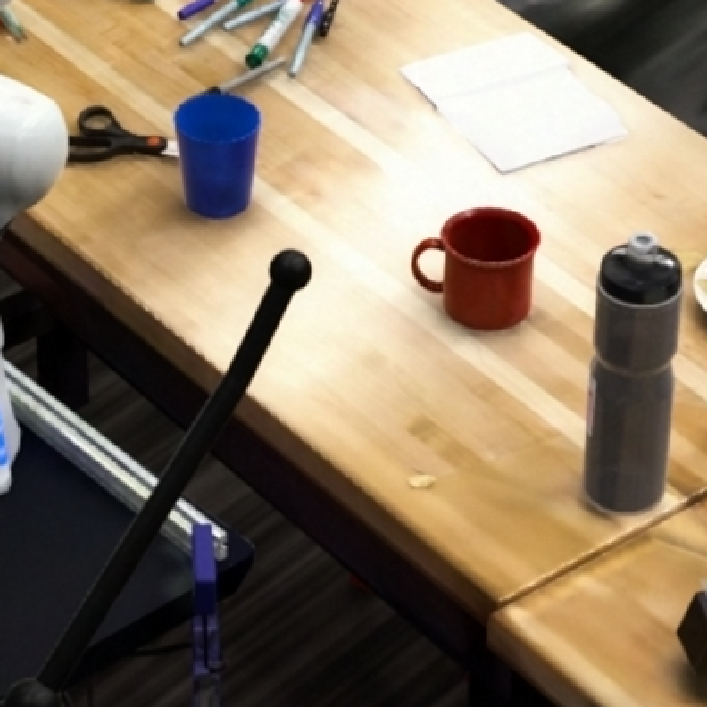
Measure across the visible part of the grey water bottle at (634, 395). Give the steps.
Actual size ~ 7.0 cm
Endpoints: (587, 392), (672, 399)
Apparent size = sqrt((672 - 587)**2 + (399 - 392)**2) = 85 px
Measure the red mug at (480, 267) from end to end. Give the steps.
Actual size ~ 11.1 cm
Endpoints: (410, 257), (533, 275)
Apparent size = sqrt((533 - 410)**2 + (275 - 257)**2) = 124 px
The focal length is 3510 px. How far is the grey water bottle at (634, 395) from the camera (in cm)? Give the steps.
Depth = focal length * actual size / apparent size = 3510 * 7.0 / 85 = 289.1 cm
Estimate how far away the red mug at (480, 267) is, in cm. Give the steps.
Depth = focal length * actual size / apparent size = 3510 * 11.1 / 124 = 314.2 cm
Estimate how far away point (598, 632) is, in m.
2.82
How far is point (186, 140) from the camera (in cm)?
324.1
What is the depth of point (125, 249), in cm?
325.2
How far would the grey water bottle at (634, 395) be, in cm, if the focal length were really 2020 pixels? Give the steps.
Depth = focal length * actual size / apparent size = 2020 * 7.0 / 85 = 166.4 cm
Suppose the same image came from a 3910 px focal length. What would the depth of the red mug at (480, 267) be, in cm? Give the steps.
Depth = focal length * actual size / apparent size = 3910 * 11.1 / 124 = 350.0 cm
